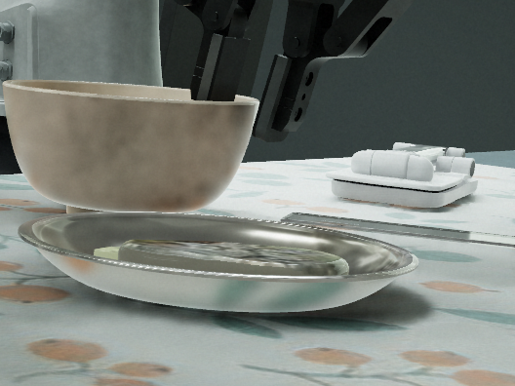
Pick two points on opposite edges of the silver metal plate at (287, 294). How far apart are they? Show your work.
Real size ≈ 11.8 cm
Opposite edges: (37, 248), (397, 276)
Size in the image = √((397 − 37)² + (276 − 248)²) = 361 px
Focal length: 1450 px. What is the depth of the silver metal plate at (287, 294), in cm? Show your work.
Distance = focal length × real size / size in the image = 1450 × 11.8 / 361 = 47.4 cm
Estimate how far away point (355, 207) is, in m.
0.79
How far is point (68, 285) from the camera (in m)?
0.50
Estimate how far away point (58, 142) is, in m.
0.63
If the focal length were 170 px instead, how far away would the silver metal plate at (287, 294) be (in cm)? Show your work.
Distance = focal length × real size / size in the image = 170 × 11.8 / 361 = 5.6 cm
